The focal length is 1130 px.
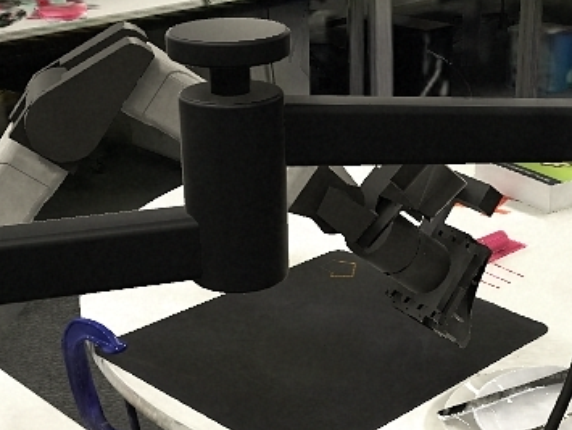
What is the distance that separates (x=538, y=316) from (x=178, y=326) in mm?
454

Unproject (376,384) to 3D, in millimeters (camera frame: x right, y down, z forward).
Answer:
(101, 190, 1257)

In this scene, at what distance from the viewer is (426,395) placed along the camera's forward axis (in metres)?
1.231

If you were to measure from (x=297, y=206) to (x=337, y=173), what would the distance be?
0.052 m

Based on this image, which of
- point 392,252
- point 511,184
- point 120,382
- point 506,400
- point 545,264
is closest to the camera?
point 392,252

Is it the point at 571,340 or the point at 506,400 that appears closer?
the point at 506,400

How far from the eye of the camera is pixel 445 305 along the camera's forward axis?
3.712 feet

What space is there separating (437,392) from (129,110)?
49.4cm

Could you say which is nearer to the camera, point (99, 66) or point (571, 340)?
point (99, 66)

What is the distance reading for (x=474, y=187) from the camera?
110.7 centimetres

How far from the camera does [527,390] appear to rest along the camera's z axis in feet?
3.836

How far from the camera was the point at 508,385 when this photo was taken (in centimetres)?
119.6

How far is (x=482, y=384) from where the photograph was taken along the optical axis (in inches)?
47.71

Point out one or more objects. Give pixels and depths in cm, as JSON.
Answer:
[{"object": "blue clamp", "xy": [74, 364], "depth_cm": 140.0}]

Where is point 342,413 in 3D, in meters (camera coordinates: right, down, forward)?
(0.060, 0.212, 1.201)

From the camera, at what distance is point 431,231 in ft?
3.677

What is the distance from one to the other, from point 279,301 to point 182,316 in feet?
0.418

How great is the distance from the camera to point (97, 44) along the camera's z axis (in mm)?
989
